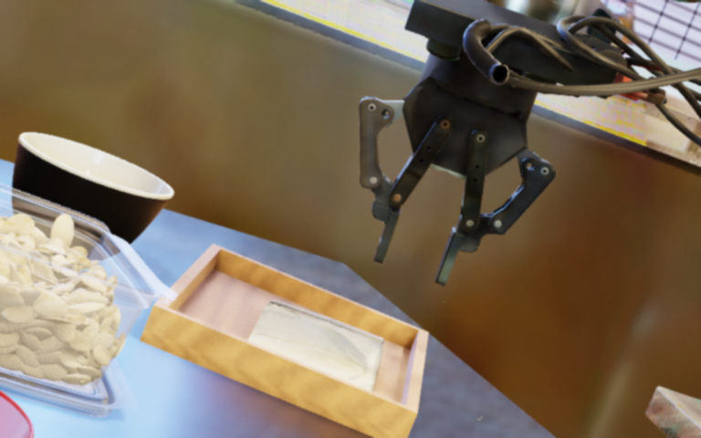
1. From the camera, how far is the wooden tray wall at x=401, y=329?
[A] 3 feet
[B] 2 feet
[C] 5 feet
C
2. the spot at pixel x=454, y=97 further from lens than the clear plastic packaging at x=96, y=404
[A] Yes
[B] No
A
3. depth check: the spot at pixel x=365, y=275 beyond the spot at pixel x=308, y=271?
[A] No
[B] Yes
B
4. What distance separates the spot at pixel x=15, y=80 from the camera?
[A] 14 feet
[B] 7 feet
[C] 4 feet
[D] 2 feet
B
